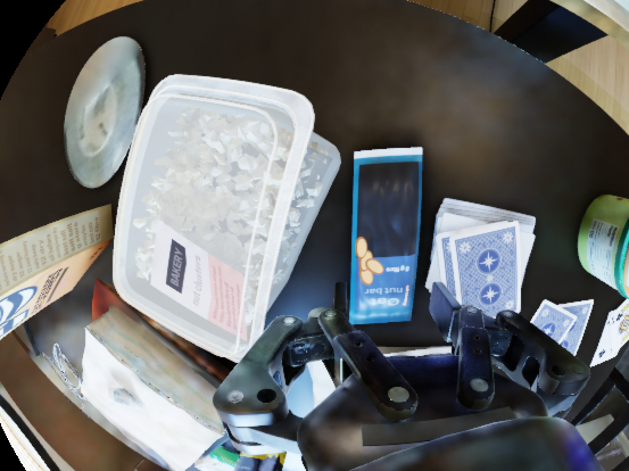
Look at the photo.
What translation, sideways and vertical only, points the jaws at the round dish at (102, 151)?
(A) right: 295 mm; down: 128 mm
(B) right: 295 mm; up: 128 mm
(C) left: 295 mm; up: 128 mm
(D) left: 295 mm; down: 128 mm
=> C
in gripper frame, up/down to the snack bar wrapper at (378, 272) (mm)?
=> Up: 3 mm
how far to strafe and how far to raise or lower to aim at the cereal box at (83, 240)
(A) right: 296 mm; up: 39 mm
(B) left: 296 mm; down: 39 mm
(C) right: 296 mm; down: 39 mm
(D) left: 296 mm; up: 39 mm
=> D
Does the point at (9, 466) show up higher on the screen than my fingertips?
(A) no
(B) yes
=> A
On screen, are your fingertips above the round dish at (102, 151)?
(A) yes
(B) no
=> B
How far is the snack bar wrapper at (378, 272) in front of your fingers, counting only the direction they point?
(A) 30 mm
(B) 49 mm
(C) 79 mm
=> A
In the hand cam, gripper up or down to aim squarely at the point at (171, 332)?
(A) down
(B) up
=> A
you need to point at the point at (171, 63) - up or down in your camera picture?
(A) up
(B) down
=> A
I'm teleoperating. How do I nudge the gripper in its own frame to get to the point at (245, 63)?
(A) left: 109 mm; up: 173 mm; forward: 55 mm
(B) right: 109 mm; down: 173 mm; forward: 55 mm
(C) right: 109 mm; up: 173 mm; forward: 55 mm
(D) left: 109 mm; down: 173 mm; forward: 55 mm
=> A
